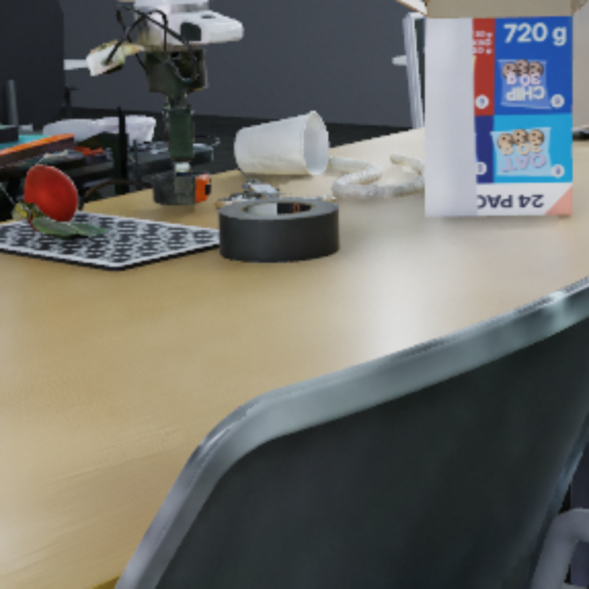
Q1. real length of the white cup seen at 306,136?
A1. 13 cm

Q2. The radish seen at 52,195 from the white rope seen at 360,183, distance?
A2. 47 cm

Q3. Teleop here, how wide is the white cup seen at 306,136 so I can set the jaws?
A3. 7 cm

Q4. what is distance of the dark tape roll seen at 306,232 to the camera
A4. 179 cm

